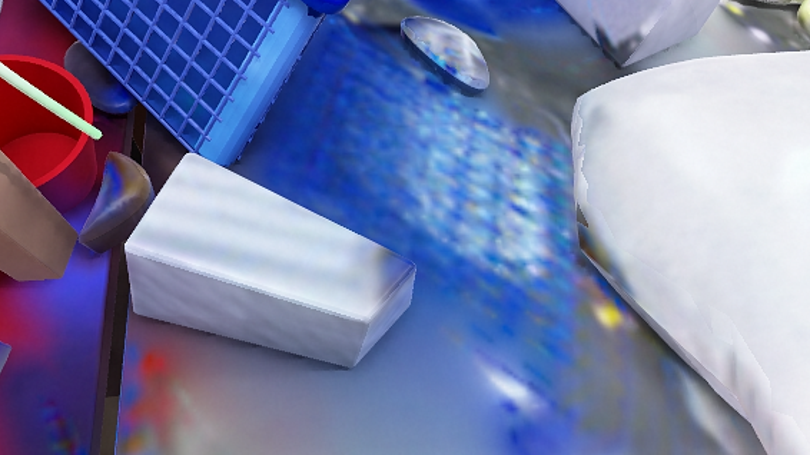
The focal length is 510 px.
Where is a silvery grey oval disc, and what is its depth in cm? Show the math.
Position in the image: (454, 45)
Edges: (406, 18), (489, 82)
Apparent span = sqrt((489 - 406)^2 + (82 - 18)^2) = 105 px
Real span: about 8.9 cm
Distance = focal length * real span / apparent span = 510 * 8.9 / 105 = 43.2 cm
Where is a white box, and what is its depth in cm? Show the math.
Position in the image: (328, 301)
Edges: (140, 220), (379, 339)
Apparent span = sqrt((379 - 140)^2 + (339 - 220)^2) = 267 px
Real span: about 13.8 cm
Distance = focal length * real span / apparent span = 510 * 13.8 / 267 = 26.4 cm
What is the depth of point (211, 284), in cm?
25.3
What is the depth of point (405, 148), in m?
0.402
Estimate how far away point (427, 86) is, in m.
0.433
